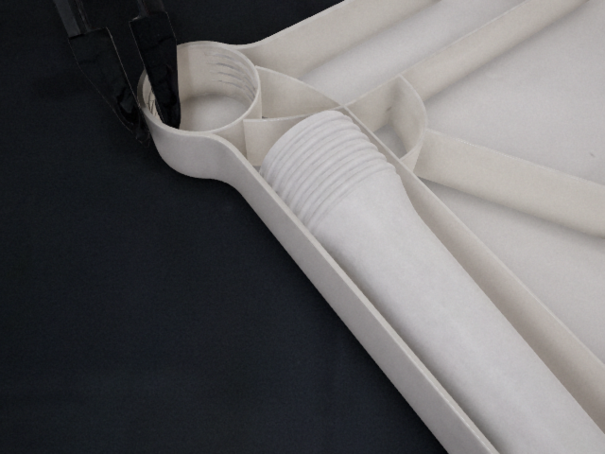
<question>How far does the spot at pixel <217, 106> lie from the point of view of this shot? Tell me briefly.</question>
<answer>Maybe 30.5 cm.</answer>
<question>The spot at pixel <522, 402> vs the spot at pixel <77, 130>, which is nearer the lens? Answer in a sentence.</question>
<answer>The spot at pixel <522, 402> sits closer.</answer>
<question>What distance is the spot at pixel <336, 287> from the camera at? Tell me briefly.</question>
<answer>Estimated at 23.2 cm.</answer>
